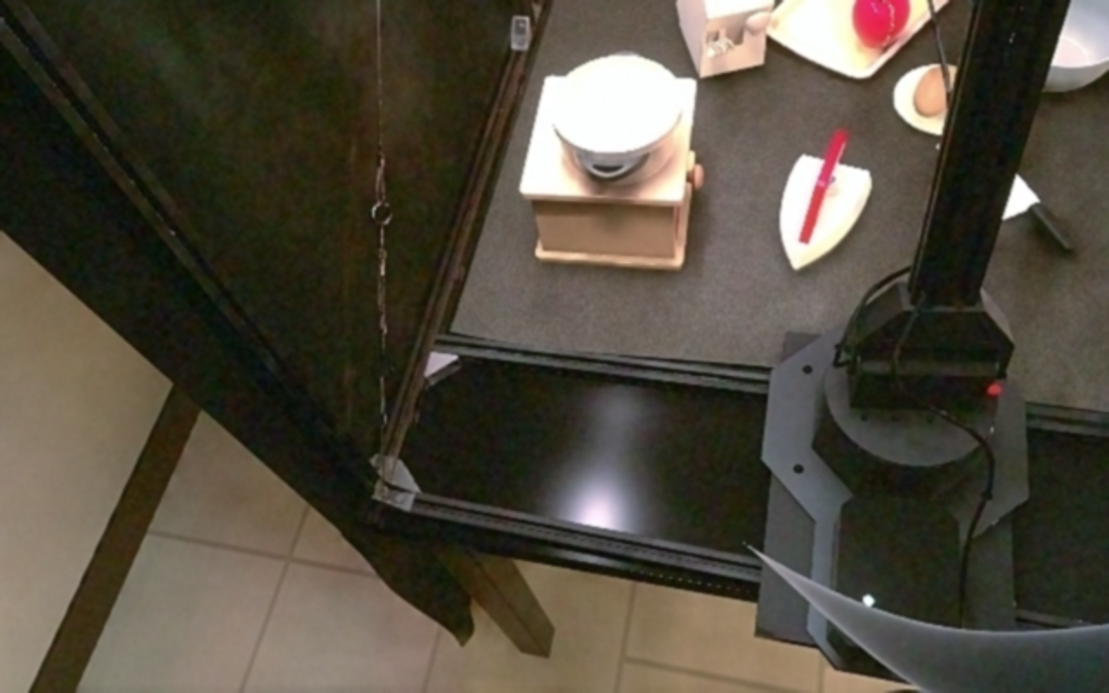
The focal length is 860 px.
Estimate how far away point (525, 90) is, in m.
1.004
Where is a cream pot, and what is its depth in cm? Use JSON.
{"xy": [612, 96], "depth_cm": 80.6}
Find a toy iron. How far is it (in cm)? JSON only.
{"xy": [804, 238], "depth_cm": 81.6}
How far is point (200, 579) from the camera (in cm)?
156.3
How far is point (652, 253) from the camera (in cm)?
84.6
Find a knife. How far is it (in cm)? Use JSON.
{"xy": [1056, 234], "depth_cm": 80.4}
